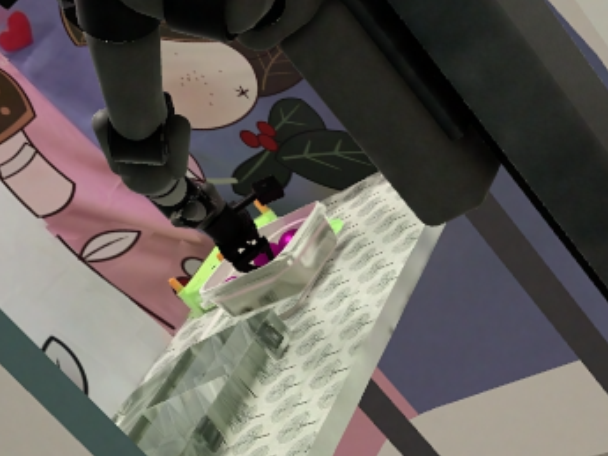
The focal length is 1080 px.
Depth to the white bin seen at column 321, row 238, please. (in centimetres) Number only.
165.4

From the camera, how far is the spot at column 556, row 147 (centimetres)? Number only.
114.5

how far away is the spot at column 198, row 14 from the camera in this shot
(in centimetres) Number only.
104.0

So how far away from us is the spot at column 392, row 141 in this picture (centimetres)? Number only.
118.1

